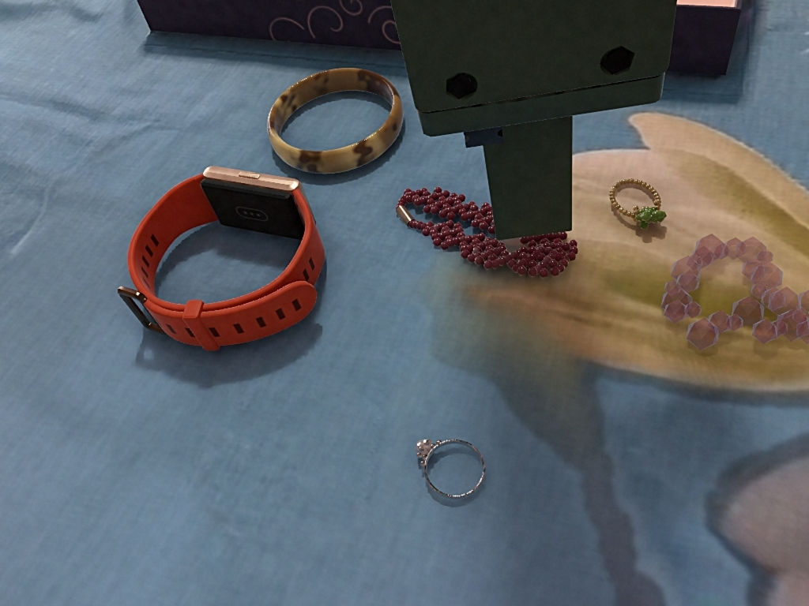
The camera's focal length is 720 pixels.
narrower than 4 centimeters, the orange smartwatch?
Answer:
no
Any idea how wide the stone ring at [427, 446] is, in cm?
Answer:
2 centimeters
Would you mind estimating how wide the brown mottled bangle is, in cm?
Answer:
6 centimeters
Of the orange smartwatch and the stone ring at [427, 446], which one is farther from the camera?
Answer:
the orange smartwatch
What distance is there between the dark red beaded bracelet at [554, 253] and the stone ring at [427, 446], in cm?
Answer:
9 centimeters
